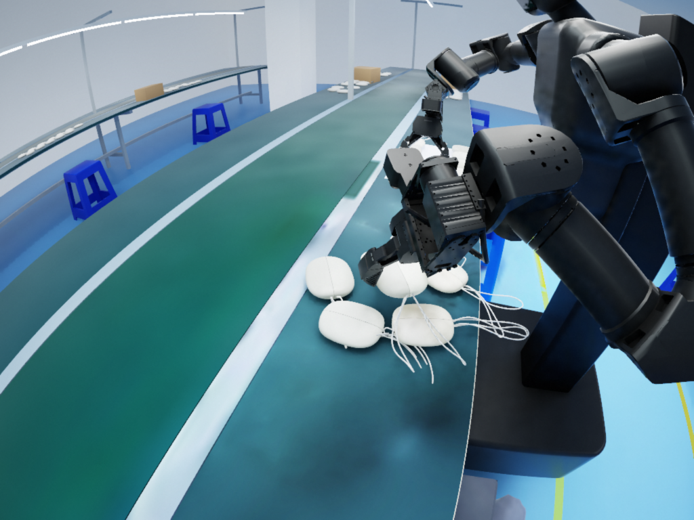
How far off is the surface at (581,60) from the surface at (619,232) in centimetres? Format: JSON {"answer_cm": 38.9}
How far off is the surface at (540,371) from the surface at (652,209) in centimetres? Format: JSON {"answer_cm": 55.0}
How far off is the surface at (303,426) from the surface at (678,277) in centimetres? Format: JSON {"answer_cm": 49.9}
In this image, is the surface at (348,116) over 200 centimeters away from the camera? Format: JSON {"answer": false}
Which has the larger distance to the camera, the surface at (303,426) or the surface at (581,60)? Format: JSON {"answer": "surface at (303,426)"}
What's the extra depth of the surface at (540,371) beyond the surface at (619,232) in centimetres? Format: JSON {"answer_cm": 31.0}
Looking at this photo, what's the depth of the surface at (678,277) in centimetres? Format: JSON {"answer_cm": 23.2}
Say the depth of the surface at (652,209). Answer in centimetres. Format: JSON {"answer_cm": 44.7}
